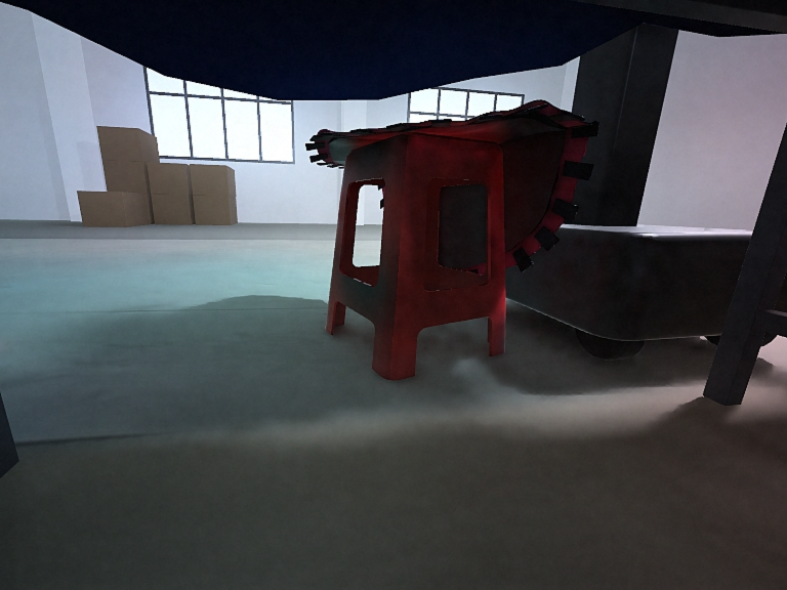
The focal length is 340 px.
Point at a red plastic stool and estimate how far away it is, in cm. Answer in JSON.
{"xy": [396, 284], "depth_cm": 69.1}
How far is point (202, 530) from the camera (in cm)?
38.1
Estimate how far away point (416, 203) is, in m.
0.67
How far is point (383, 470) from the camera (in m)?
0.47
